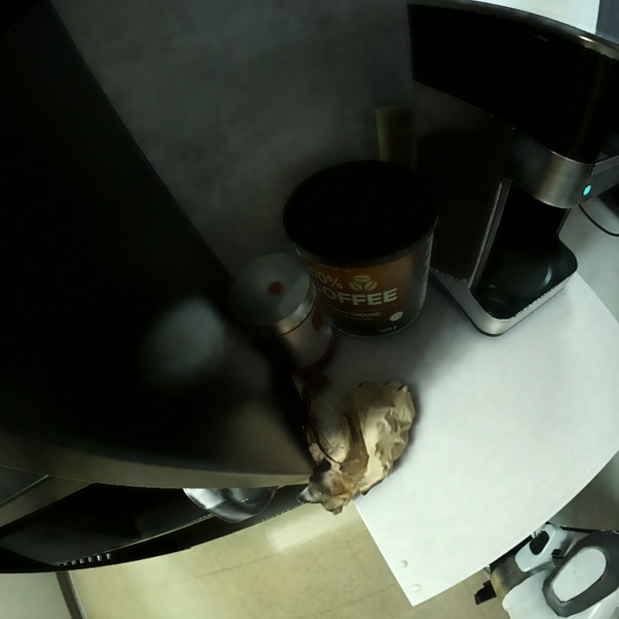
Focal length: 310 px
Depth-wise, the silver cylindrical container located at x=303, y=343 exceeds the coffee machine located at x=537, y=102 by 19.5 cm.
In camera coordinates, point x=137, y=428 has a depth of 9.2 cm.
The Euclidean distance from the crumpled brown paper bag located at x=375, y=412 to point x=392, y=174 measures 26.3 cm.
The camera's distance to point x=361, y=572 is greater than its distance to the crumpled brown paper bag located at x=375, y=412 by 53.0 cm.
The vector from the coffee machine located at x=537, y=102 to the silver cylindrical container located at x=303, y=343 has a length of 30.3 cm.
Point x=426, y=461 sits 30.5 cm from the camera.
